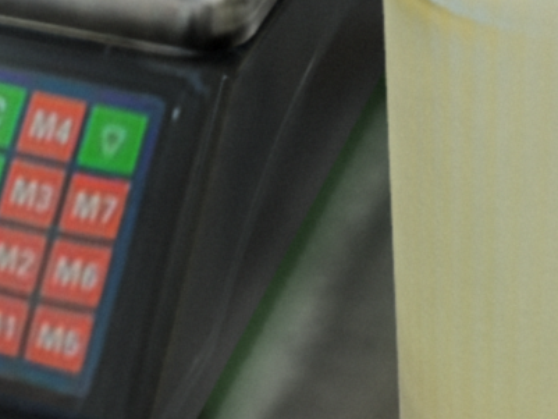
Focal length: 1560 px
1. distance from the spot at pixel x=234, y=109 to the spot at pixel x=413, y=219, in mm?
Approximately 94 mm
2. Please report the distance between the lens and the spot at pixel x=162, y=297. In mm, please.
Approximately 386 mm
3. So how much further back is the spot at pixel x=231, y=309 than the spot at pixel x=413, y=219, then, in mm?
Approximately 113 mm
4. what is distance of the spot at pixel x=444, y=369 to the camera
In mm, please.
Approximately 332 mm
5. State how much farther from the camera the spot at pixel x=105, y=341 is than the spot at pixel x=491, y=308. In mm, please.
Approximately 78 mm
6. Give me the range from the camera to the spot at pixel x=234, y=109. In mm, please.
Approximately 396 mm
